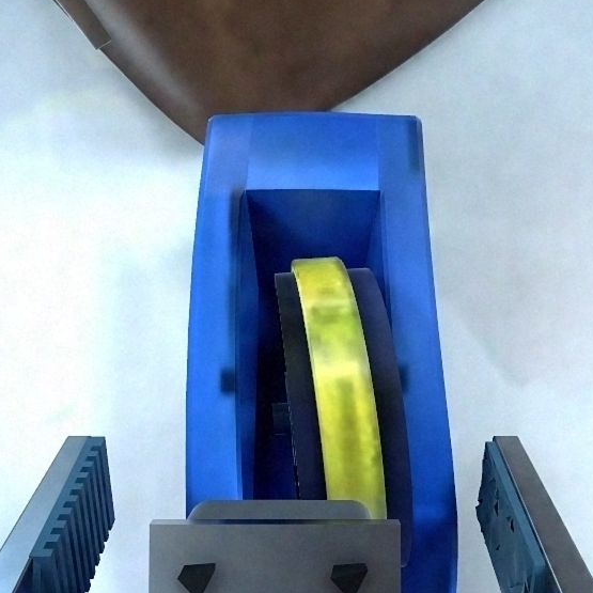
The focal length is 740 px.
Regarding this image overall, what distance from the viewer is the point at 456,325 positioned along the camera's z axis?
0.27m

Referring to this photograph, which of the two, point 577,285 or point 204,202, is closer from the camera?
point 204,202

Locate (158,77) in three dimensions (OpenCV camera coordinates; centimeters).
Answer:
(-4.9, -7.8, 26.3)

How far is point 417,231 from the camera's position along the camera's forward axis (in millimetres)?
185

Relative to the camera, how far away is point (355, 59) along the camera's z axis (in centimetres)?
26.8

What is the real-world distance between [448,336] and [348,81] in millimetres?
103

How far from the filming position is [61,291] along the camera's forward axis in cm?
27.4

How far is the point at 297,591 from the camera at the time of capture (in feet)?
0.26

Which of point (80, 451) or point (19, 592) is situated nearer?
point (19, 592)

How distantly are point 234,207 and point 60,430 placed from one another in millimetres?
118

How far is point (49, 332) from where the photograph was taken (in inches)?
10.57

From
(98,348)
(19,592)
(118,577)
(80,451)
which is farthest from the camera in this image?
(98,348)

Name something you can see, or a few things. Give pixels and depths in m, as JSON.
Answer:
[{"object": "yellow tape roll", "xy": [353, 398], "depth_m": 0.152}]

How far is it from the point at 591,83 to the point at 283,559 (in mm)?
275

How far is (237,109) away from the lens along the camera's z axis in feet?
0.85

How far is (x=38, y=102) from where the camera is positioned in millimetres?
301

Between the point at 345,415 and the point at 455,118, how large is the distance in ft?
0.59

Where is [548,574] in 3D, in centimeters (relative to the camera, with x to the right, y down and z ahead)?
(4.6, 5.0, 13.4)
